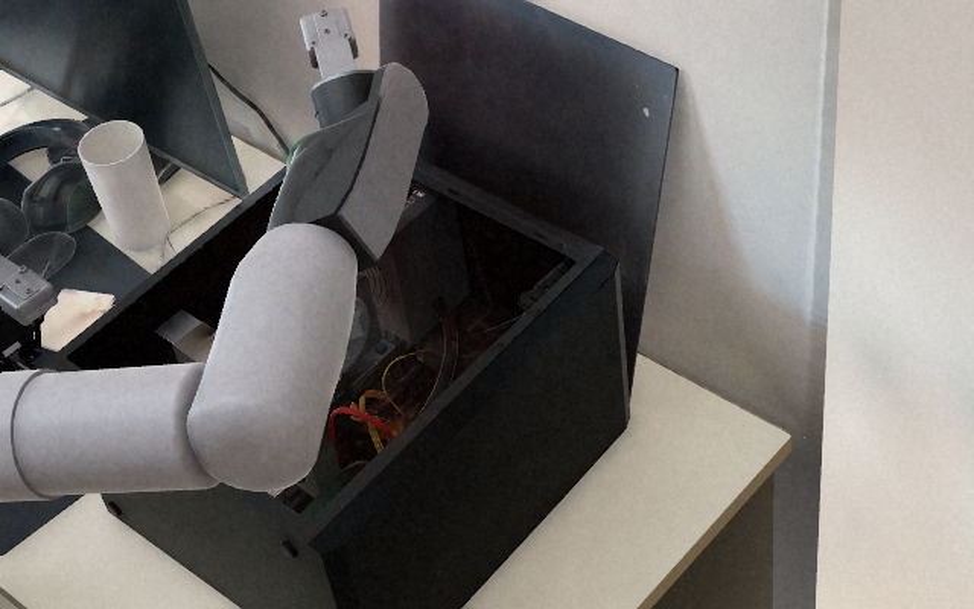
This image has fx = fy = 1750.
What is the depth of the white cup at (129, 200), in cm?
198.7
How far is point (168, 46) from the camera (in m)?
1.830
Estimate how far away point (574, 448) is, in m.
1.668
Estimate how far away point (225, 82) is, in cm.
207.3
